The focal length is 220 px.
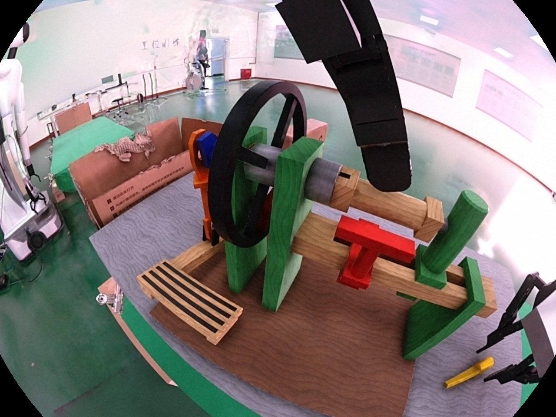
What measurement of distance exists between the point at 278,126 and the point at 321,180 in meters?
0.051

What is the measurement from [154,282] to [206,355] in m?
0.084

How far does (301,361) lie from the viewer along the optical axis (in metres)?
0.162

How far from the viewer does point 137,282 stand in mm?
217

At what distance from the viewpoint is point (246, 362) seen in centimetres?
15.8

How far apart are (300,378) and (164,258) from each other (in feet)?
0.706

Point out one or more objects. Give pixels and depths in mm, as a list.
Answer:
- silver clip (117,306): 325 mm
- treadle (207,317): 131 mm
- green post (473,207): 85 mm
- flywheel (220,205): 100 mm
- wooden cylinder (372,199): 116 mm
- yellow peg (446,384): 125 mm

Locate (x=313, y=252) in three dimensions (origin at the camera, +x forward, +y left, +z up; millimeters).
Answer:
(150, -25, -31)

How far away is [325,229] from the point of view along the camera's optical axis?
15.9 centimetres

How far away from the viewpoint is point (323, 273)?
9.60 inches

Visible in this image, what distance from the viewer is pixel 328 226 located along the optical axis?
0.162 m

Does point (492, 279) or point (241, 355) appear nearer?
point (241, 355)

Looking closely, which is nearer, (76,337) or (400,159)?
(400,159)

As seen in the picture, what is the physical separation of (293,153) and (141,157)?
2.149 feet

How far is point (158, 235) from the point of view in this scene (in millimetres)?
281

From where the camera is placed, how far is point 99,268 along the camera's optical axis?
1060 millimetres

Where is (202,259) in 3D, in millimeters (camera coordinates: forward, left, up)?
(199, 74, -50)

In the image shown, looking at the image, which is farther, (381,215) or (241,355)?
(241,355)
